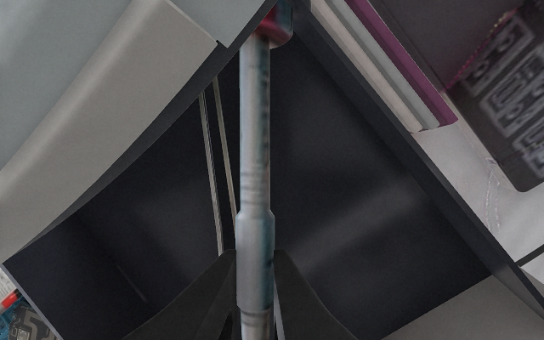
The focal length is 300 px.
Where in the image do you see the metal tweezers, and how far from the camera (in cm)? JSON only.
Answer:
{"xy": [205, 125], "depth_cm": 10.1}

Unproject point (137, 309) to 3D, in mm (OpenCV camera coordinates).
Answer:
(-53, 55, 119)

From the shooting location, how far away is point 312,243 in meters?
0.11

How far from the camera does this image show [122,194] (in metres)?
0.12

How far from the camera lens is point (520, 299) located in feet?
0.28

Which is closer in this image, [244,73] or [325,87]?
[244,73]

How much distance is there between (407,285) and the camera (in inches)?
4.16

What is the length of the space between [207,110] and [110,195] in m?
0.05

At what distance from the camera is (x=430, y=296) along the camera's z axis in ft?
0.34

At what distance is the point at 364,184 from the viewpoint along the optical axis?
10.3cm

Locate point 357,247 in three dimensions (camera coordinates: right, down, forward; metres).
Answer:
(0.030, 0.027, 0.107)

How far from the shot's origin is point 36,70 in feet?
0.09

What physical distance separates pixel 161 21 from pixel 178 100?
0.109 ft

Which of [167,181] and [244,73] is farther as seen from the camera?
[167,181]

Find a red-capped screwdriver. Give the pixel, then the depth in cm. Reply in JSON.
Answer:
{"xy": [257, 297], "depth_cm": 7.5}

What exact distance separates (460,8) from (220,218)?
0.572 feet

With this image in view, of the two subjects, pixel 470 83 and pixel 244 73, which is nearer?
pixel 244 73

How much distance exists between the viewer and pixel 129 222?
0.393 ft

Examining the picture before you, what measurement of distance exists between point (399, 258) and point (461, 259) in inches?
0.79
